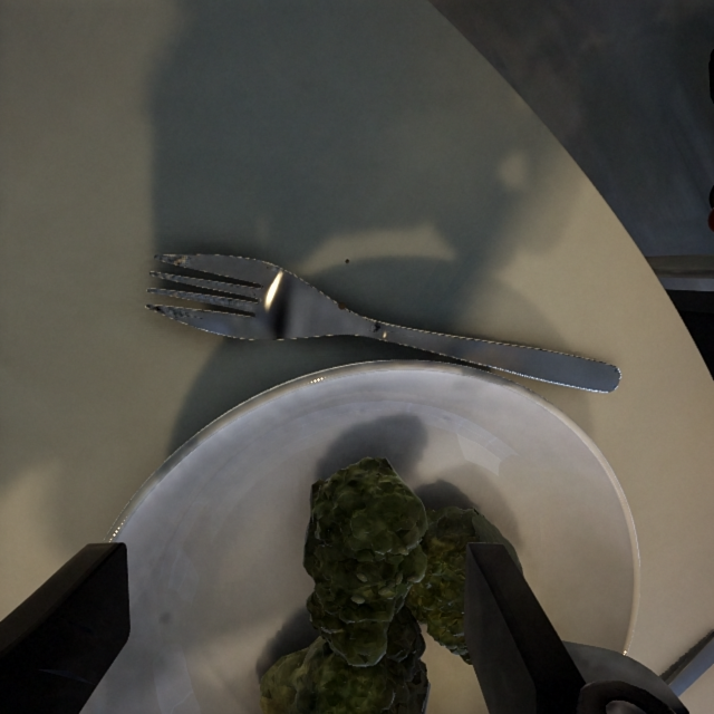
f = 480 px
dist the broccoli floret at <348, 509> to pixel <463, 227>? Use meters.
0.113
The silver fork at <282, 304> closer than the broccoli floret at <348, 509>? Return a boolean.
False
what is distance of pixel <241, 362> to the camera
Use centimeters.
17.7
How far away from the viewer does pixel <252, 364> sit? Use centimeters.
17.8
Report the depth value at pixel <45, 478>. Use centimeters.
17.0
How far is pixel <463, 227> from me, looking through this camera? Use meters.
0.186
